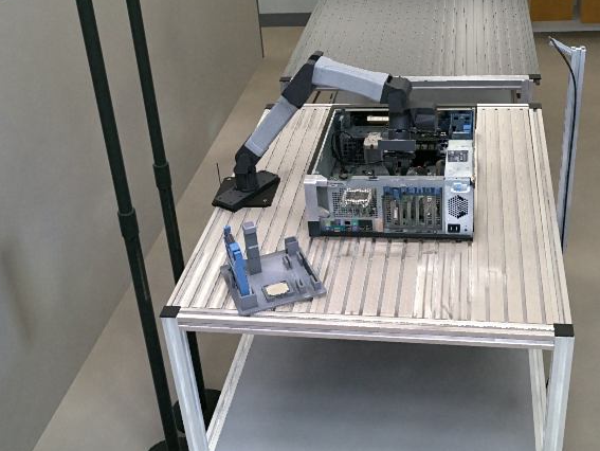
The camera's distance to the hard drive seen at (231,251) comes out to 6.2 feet.
From the viewpoint of this photo, the grey parts holder seen at (272,270) is 6.8 feet away.
Along the camera's viewing axis, the spot at pixel (383,364) is 8.3 feet out.
The distance from the spot at pixel (73,260) to the grey parts holder seen at (272,270) is 3.2 feet.
